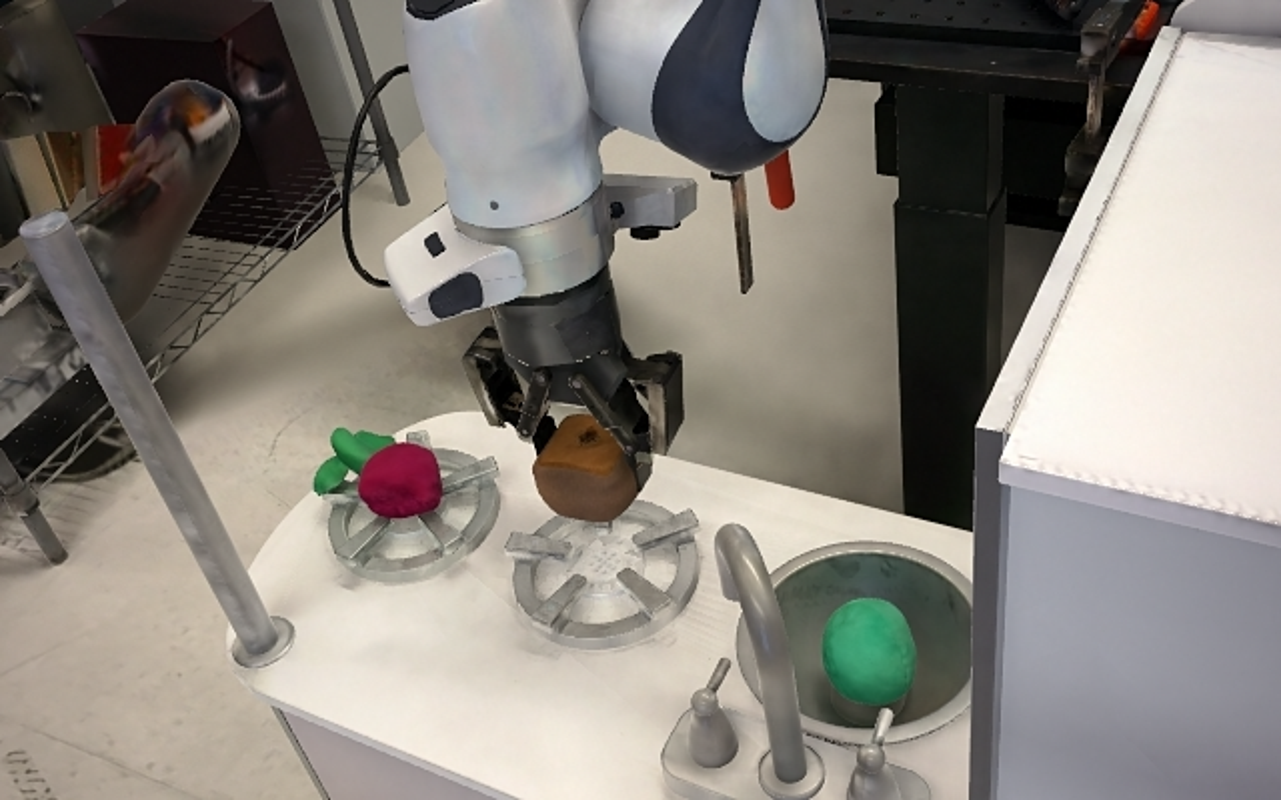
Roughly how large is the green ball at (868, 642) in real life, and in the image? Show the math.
Actual size ~ 6.9 cm
Edge pixels: (868, 598), (868, 706)
Size in the image = 706 - 598 = 108 px
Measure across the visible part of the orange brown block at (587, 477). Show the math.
Actual size ~ 6.8 cm
Edge pixels: (549, 440), (622, 512)
Size in the image = sqrt((622 - 549)**2 + (512 - 440)**2) = 103 px
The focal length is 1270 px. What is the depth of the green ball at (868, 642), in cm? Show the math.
Depth = focal length * actual size / size in the image = 1270 * 6.9 / 108 = 81.1 cm
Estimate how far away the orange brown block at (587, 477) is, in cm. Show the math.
Depth = focal length * actual size / size in the image = 1270 * 6.8 / 103 = 83.8 cm
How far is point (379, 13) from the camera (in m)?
2.275
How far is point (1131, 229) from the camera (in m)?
0.472
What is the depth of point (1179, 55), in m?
0.565
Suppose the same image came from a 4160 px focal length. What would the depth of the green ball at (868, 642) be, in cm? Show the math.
Depth = focal length * actual size / size in the image = 4160 * 6.9 / 108 = 265.8 cm
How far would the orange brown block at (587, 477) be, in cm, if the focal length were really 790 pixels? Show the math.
Depth = focal length * actual size / size in the image = 790 * 6.8 / 103 = 52.2 cm
